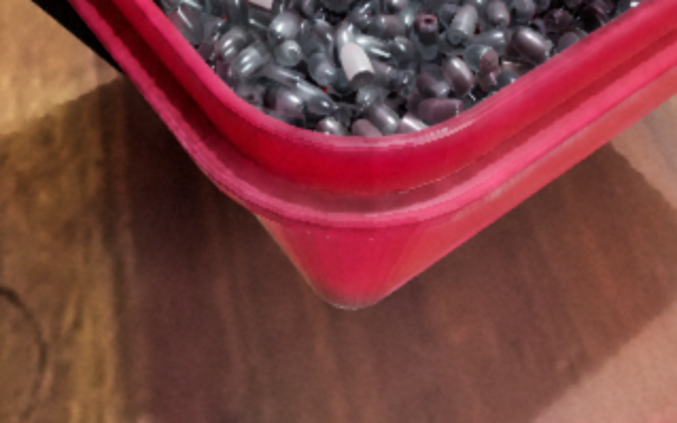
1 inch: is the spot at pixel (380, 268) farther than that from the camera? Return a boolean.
True
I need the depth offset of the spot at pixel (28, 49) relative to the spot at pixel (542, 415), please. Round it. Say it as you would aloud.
Two inches.
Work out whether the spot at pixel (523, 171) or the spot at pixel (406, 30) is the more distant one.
The spot at pixel (406, 30).
